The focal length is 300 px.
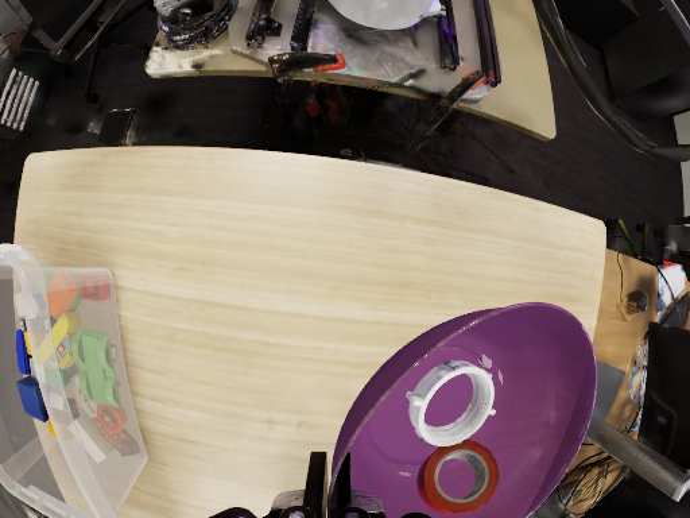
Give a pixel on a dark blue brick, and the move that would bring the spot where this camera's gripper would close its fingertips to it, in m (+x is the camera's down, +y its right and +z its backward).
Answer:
[20, 339], offset (0.016, -0.445, -0.118)

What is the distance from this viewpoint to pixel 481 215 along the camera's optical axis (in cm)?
32.1

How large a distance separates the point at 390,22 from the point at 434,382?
1.351 ft

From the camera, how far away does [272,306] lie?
11.87 inches

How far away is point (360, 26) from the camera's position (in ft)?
1.15

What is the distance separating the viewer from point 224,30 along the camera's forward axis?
13.34 inches

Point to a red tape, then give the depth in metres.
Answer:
[430,493], 0.135 metres

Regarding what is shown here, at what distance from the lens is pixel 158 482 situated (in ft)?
0.95

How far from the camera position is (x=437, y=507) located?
0.13 meters

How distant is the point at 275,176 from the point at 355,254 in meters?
0.12

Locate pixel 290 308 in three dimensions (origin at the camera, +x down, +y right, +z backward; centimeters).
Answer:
(5.0, -5.6, -30.3)

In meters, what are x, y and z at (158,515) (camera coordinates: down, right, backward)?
(0.410, -0.298, -0.291)

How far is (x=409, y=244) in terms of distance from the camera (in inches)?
12.34

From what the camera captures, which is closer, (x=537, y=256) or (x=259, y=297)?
(x=259, y=297)

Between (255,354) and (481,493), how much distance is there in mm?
250

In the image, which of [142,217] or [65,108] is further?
[65,108]

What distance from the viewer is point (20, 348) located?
0.23m

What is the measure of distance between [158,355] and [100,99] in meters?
1.56
